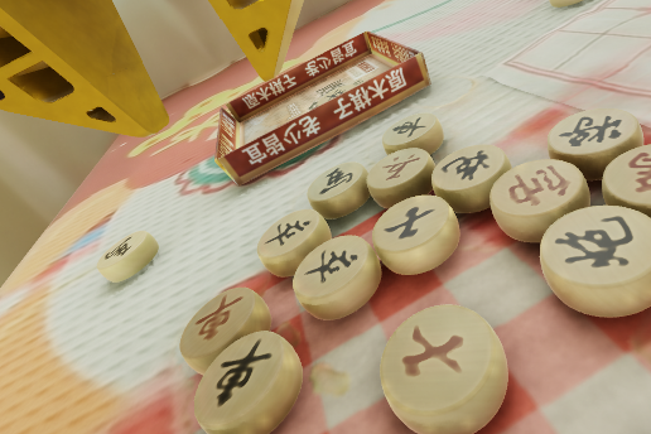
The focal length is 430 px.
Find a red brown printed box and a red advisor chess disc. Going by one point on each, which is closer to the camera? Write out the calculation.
Red brown printed box: at (281, 115), depth ~ 31.5 cm
Red advisor chess disc: at (440, 377), depth ~ 8.5 cm
Depths: 8.5 < 31.5
Answer: red advisor chess disc
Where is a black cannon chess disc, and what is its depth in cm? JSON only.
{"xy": [607, 268], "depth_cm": 8.9}
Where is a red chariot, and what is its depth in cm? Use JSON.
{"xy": [220, 313], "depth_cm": 13.2}
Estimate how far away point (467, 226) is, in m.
0.134
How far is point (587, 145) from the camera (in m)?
0.125
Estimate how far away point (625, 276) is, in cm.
8.6
